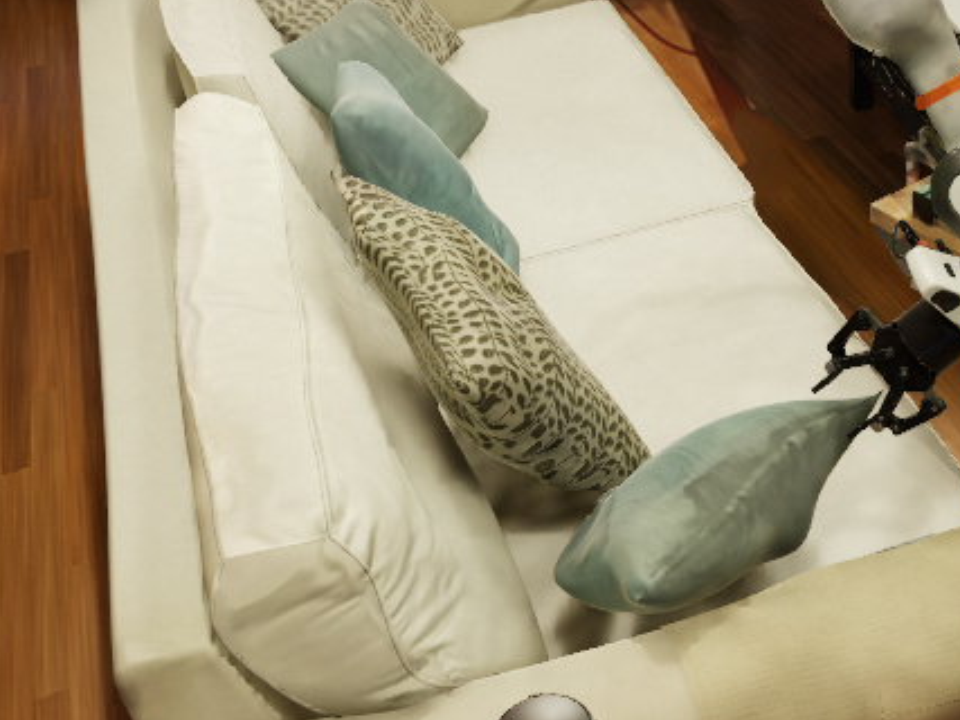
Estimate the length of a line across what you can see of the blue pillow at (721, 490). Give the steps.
Actual span ~ 16.6 cm
Opposite edges: (690, 432), (760, 564)
Span in pixels = sqrt((760 - 690)**2 + (564 - 432)**2) = 149 px
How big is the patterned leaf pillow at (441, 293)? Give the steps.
Actual span ~ 50.1 cm
Opposite edges: (347, 175), (597, 490)
Span in pixels = sqrt((597 - 347)**2 + (490 - 175)**2) = 402 px
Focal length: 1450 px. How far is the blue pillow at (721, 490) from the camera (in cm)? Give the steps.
Depth = focal length * actual span / span in pixels = 1450 * 16.6 / 149 = 161.5 cm
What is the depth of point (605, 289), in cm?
229.5
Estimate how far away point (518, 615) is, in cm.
160.4
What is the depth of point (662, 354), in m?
2.14
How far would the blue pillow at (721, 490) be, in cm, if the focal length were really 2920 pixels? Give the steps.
Depth = focal length * actual span / span in pixels = 2920 * 16.6 / 149 = 325.3 cm
